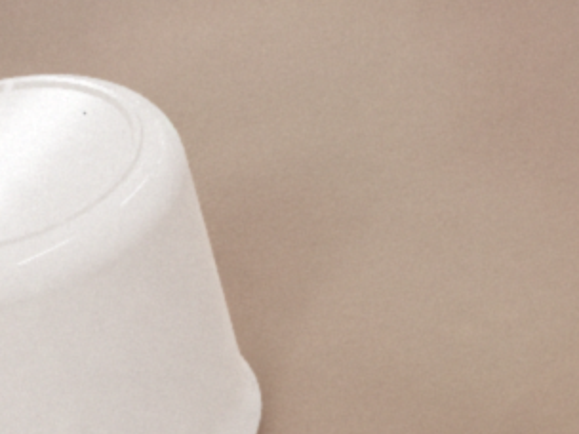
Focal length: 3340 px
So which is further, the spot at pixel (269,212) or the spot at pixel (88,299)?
the spot at pixel (269,212)

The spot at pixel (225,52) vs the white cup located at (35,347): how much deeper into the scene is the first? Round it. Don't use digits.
twenty-one centimetres

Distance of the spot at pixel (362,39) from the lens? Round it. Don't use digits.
ninety-five centimetres

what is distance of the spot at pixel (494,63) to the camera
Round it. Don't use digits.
ninety-two centimetres

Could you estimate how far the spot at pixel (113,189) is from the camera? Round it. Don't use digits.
seventy-five centimetres

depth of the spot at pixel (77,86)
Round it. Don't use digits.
seventy-nine centimetres

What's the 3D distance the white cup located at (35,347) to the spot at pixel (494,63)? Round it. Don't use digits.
twenty-two centimetres

